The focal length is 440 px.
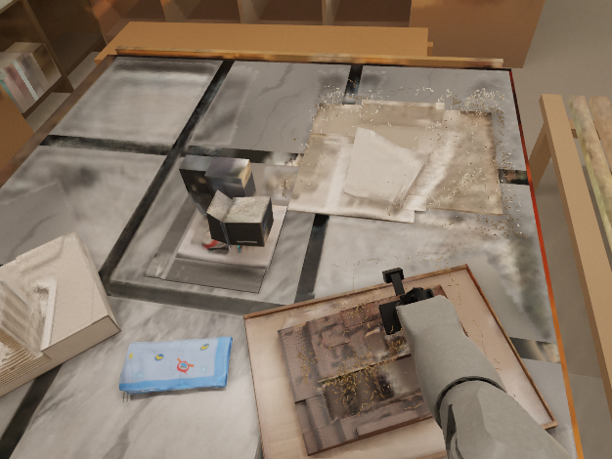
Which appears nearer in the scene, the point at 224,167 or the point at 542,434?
the point at 542,434

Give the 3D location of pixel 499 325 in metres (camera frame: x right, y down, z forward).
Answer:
(0.476, 0.237, 1.101)

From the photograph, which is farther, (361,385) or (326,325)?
(326,325)

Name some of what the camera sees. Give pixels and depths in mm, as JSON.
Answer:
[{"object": "building model", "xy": [215, 226], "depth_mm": 1193}, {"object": "beige architectural model", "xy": [21, 337], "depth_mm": 1017}, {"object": "light blue towel", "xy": [138, 373], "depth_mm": 1065}, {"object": "beige rectangular slab", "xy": [422, 157], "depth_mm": 1462}]

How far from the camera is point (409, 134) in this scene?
5.259 ft

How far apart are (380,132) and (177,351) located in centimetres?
102.6

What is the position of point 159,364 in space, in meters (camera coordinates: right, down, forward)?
(-0.358, 0.331, 1.090)

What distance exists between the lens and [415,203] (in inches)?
54.55

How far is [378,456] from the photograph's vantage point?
0.941m

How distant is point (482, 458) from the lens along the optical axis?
427mm

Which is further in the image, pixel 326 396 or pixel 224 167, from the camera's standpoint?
pixel 224 167

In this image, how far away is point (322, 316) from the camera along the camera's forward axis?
1.157 meters

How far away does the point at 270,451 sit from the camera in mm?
961

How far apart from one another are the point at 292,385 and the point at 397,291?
0.321m

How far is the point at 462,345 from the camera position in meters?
0.624

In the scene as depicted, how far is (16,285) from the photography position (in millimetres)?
1192

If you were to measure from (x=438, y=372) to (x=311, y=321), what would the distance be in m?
0.551

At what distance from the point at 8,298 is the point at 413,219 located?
107.6 cm
